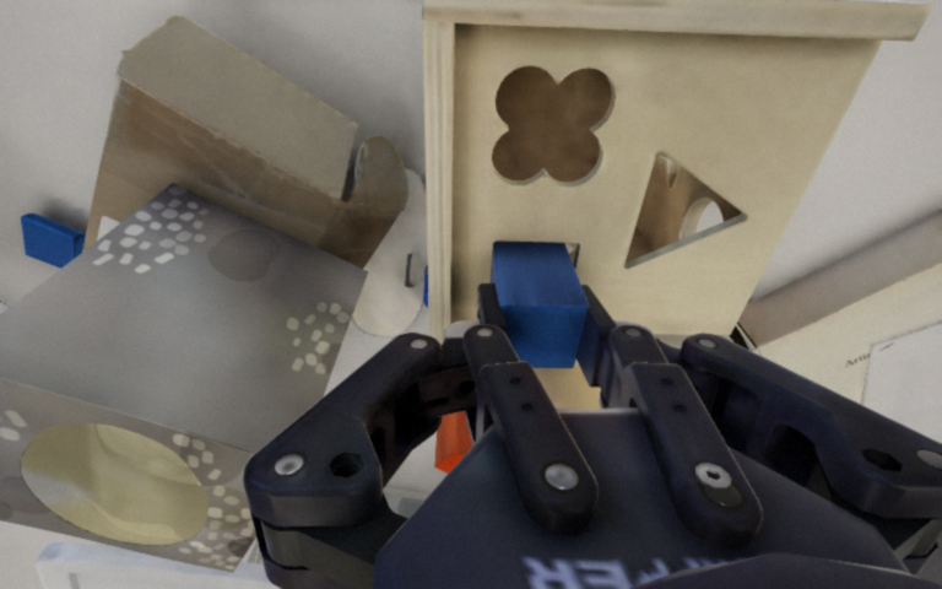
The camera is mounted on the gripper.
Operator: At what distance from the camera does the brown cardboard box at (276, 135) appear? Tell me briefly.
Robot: Roughly 22.8 cm.
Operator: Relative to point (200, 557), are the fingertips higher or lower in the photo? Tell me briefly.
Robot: The fingertips are higher in the photo.
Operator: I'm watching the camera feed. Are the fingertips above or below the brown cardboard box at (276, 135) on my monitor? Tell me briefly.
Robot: In the photo, the fingertips are below the brown cardboard box at (276, 135).
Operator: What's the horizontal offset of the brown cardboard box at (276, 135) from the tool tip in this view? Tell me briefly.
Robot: 11.8 cm to the left.
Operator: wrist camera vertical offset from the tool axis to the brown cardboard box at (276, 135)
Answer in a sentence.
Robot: You need 5.4 cm up.
